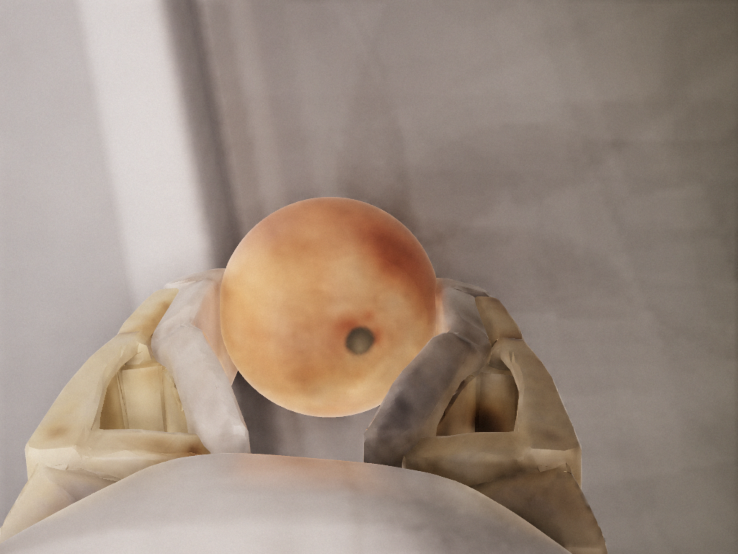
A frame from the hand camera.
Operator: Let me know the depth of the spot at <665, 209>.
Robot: approximately 23.9 centimeters
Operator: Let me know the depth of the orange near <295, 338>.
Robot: approximately 17.1 centimeters
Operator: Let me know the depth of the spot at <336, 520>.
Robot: approximately 8.0 centimeters
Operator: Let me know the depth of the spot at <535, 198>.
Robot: approximately 23.9 centimeters
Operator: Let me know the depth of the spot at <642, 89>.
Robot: approximately 23.8 centimeters
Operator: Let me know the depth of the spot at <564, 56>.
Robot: approximately 23.8 centimeters
